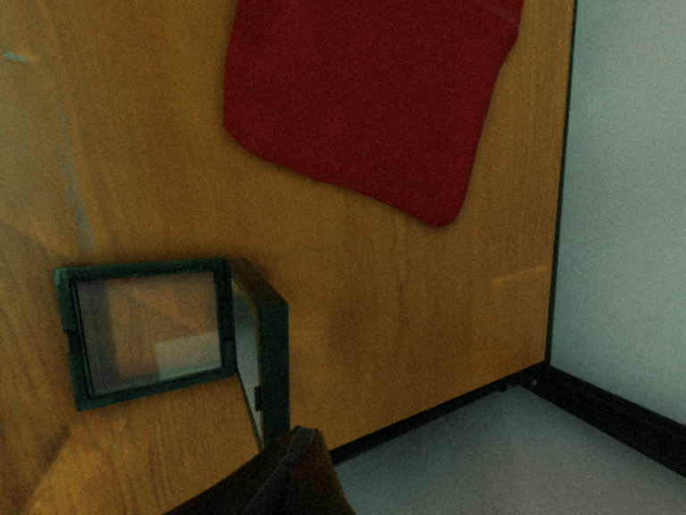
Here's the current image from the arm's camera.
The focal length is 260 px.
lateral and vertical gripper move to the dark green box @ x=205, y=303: Left by 6.3 cm and up by 2.6 cm
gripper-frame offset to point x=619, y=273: Right by 28.9 cm, up by 3.3 cm and forward by 20.1 cm
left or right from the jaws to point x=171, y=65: Left
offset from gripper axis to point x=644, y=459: Right by 28.2 cm and down by 13.3 cm
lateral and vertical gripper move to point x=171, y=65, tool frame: Left by 7.4 cm and up by 14.4 cm
